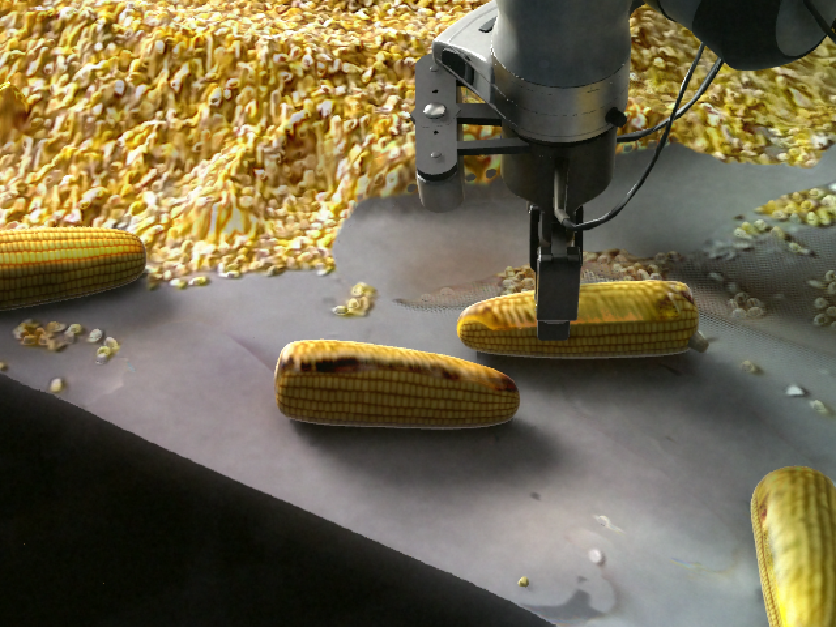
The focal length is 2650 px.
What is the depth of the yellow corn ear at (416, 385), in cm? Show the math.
Physical span ≈ 16.3 cm
Opposite edges: (274, 380), (518, 390)
Span in pixels = √((518 − 274)² + (390 − 380)²) = 244 px
Depth = focal length × physical span ÷ span in pixels = 2650 × 16.3 ÷ 244 = 177.0 cm
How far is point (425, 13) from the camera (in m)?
2.13
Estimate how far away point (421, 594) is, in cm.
165.7
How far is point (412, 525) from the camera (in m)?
1.71
